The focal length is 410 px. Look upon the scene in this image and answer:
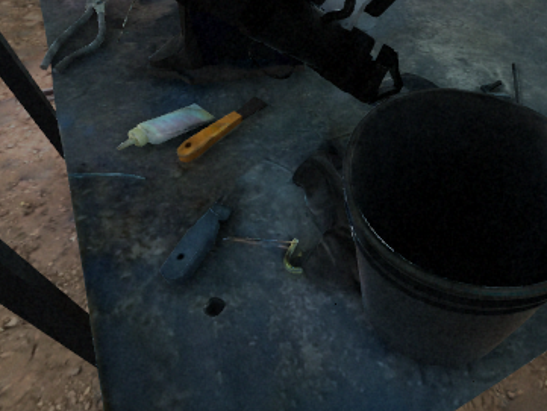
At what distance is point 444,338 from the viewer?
0.278 metres

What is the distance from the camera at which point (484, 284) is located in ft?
1.245

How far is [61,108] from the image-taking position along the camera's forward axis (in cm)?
67.2

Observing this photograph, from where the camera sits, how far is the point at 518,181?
322mm

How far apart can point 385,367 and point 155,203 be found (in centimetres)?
32.3

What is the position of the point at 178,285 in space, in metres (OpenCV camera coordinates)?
(-0.084, 0.081, 0.450)

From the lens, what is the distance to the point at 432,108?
322mm

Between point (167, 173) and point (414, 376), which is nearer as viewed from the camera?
point (414, 376)

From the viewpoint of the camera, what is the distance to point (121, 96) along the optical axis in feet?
2.223

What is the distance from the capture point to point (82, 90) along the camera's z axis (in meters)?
0.697

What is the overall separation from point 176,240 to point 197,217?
35 mm

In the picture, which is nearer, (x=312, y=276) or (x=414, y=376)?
(x=414, y=376)

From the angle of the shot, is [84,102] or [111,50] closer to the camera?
[84,102]

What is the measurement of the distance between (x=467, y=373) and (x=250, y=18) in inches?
15.17

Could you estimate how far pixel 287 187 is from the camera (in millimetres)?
518

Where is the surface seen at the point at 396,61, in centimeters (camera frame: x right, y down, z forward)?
(14.7, -16.9, 45.9)

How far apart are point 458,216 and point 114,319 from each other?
0.353m
